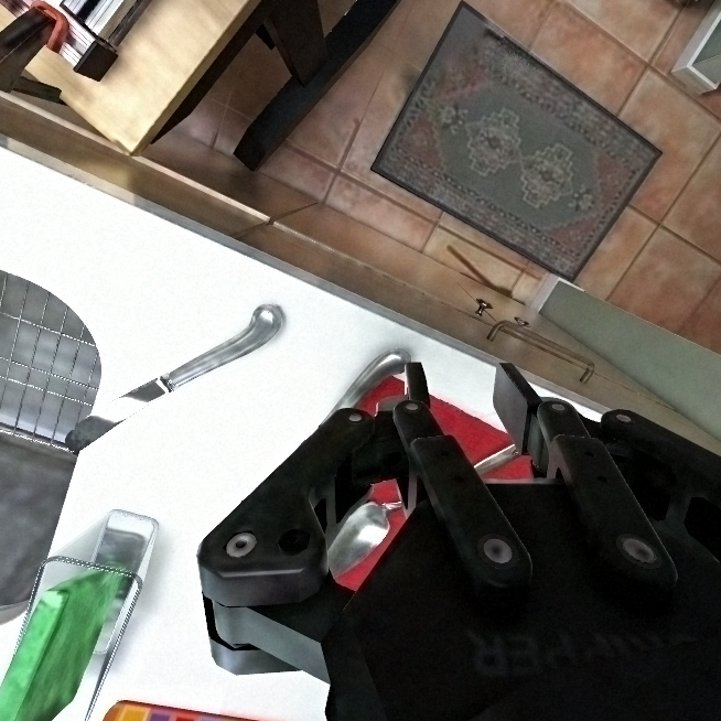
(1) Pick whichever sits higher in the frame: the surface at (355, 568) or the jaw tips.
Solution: the jaw tips
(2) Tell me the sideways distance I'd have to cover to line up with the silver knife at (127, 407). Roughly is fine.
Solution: left by 26 cm
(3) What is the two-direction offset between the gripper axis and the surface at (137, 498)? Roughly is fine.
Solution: left by 27 cm and down by 19 cm
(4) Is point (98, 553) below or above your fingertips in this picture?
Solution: below
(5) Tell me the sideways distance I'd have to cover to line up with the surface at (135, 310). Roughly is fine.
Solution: left by 23 cm
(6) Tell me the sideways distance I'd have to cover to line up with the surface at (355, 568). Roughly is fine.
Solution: left by 7 cm
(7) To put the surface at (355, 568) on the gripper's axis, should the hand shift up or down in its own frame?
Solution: down
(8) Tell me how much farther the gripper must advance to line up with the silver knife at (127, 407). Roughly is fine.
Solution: roughly 14 cm
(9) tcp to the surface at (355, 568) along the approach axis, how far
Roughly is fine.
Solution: roughly 17 cm
